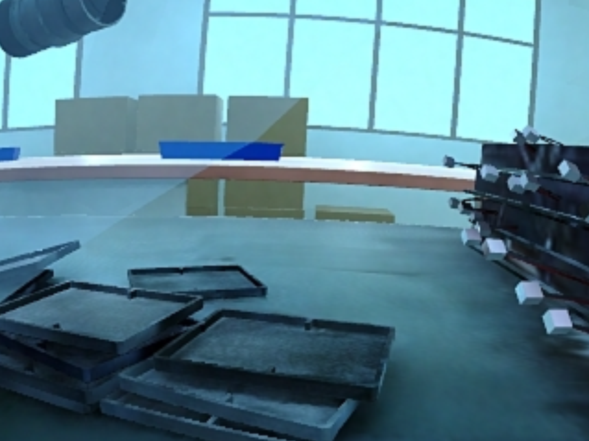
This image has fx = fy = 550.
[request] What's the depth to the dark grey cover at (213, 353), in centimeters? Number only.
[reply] 7.8
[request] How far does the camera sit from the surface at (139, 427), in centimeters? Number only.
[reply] 6.6
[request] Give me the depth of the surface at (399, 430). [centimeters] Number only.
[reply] 6.7
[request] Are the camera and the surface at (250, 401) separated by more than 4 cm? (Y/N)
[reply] Y
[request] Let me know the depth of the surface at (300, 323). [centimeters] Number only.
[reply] 9.2
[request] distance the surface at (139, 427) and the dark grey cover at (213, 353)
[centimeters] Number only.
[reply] 1.7
